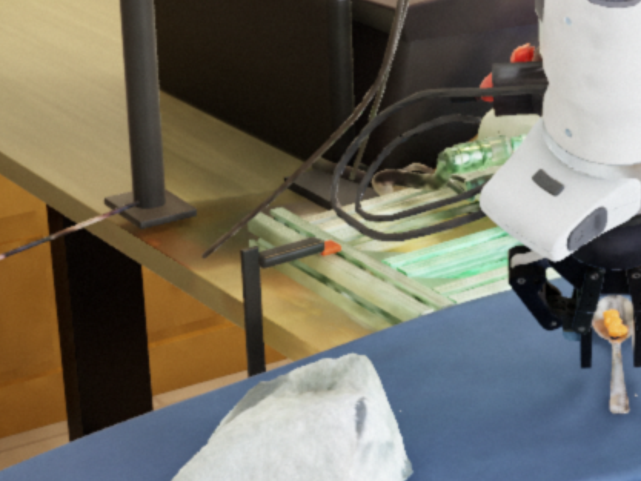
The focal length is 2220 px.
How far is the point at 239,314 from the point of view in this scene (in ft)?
6.249

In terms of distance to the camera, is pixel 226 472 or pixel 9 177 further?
pixel 9 177

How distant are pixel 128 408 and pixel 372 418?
1.667 meters

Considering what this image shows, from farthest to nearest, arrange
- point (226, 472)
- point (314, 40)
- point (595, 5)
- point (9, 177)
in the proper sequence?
point (9, 177), point (314, 40), point (226, 472), point (595, 5)

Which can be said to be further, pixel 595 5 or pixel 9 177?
pixel 9 177

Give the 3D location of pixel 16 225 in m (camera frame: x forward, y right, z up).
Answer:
(3.361, -0.461, 0.023)

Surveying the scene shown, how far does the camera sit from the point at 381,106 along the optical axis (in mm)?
2119

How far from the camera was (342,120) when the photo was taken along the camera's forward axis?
83.73 inches

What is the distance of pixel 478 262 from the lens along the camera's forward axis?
6.158 feet

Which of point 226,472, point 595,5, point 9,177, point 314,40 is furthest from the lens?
point 9,177

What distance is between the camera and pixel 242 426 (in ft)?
4.418

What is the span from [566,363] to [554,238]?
245 millimetres

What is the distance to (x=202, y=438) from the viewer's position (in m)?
1.422

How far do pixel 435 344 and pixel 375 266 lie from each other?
1.005ft

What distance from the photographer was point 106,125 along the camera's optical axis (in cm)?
234.1

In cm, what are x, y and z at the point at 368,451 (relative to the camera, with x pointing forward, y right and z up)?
(131.4, 2.8, -12.5)

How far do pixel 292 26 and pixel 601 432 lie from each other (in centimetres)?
84.0

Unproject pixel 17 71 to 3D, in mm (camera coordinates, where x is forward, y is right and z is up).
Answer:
(2530, -345, 193)

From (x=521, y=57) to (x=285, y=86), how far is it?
0.346m

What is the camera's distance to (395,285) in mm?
1826

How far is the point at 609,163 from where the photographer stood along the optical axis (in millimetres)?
1283

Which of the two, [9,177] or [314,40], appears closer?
[314,40]

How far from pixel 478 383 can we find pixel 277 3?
2.516 feet
